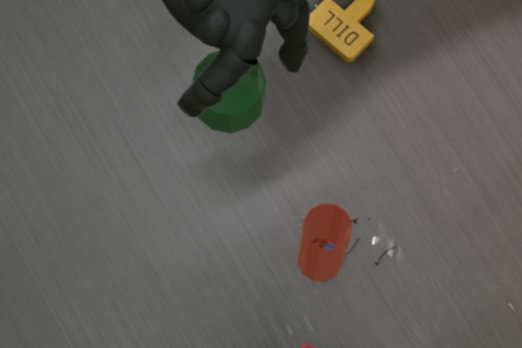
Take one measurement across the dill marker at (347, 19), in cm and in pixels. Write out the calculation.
True span ~ 5.3 cm
Edge pixels: (324, 0), (372, 40)
Span in the image = sqrt((372 - 324)**2 + (40 - 0)**2) = 62 px
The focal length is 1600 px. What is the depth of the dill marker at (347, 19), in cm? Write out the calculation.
Distance = focal length * true span / span in the image = 1600 * 5.3 / 62 = 136.8 cm
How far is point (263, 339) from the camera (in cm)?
124.1
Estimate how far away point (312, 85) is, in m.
1.32
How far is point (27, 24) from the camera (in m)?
1.31
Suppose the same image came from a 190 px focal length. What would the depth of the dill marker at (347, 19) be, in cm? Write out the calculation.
Distance = focal length * true span / span in the image = 190 * 5.3 / 62 = 16.2 cm
